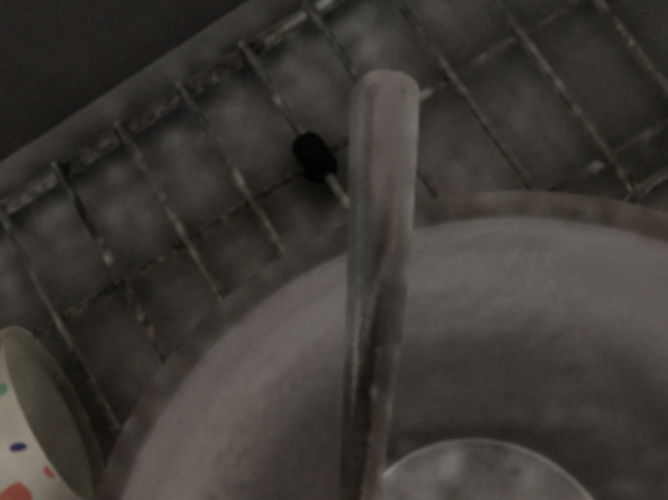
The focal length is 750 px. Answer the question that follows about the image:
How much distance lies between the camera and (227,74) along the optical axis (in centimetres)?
27.9

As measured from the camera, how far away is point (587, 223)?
0.17 m

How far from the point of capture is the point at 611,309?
0.21 m

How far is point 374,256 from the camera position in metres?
0.12

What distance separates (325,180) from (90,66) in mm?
92

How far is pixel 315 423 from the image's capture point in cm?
22.4

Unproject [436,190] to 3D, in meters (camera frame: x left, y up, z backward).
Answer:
(-0.033, 0.019, -0.257)

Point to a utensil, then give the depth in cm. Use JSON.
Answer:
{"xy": [370, 190], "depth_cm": 12.1}

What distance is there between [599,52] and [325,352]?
0.16 m

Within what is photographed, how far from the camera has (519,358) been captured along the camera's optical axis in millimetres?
224

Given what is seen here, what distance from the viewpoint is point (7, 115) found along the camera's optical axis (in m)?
0.26

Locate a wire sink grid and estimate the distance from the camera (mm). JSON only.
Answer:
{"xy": [307, 156], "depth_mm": 261}

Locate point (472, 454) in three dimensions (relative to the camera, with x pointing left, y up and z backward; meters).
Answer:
(-0.042, -0.064, -0.234)

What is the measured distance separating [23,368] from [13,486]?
0.04 m

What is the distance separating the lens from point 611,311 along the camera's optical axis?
206 mm
